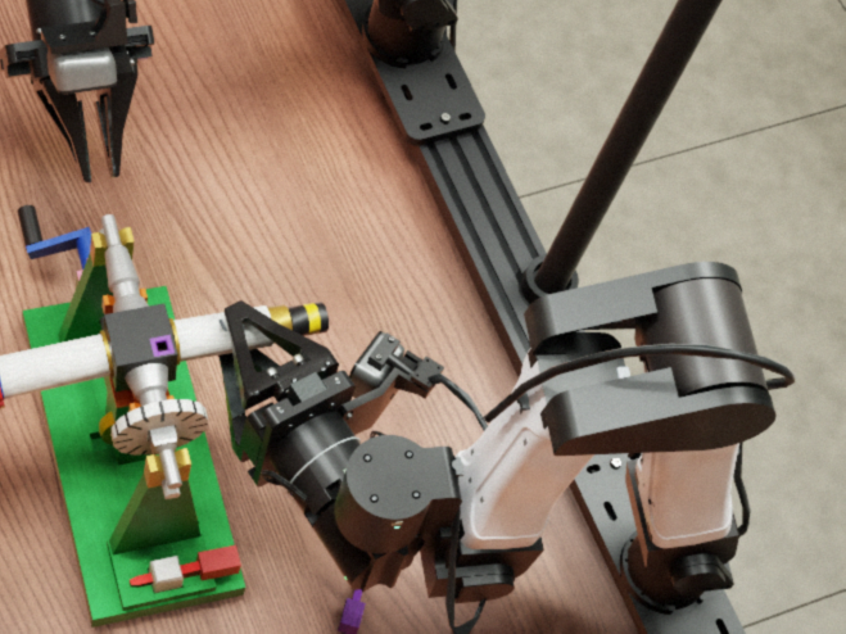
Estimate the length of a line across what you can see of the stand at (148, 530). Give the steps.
Real span ≈ 6.4 cm
Endpoints: (110, 538), (197, 520)
Span in pixels = √((197 − 110)² + (538 − 520)²) = 89 px
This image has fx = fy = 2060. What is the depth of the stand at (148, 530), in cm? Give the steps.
Depth = focal length × real span ÷ span in pixels = 2060 × 6.4 ÷ 89 = 148.1 cm
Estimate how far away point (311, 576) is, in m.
1.515
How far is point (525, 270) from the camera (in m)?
1.632
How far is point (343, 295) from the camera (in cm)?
163.5
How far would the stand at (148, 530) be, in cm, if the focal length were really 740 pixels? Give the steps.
Depth = focal length × real span ÷ span in pixels = 740 × 6.4 ÷ 89 = 53.2 cm
